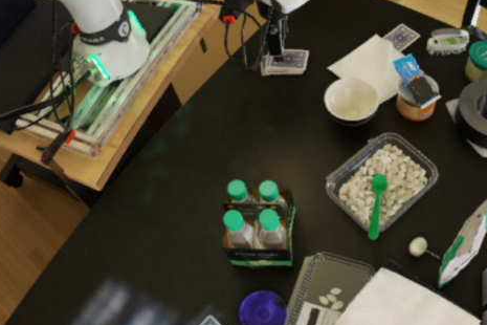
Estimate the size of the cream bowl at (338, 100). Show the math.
Physical size: about 11.3 cm
Edge pixels: (324, 101), (379, 101)
Size in the image = 379 - 324 = 55 px
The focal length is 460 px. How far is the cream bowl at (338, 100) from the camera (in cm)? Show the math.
Depth = focal length * physical size / size in the image = 460 * 11.3 / 55 = 94.5 cm
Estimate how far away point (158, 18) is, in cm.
108.0
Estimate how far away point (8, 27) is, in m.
1.14
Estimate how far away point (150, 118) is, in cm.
115.5
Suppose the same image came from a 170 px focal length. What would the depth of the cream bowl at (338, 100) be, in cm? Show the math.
Depth = focal length * physical size / size in the image = 170 * 11.3 / 55 = 34.9 cm
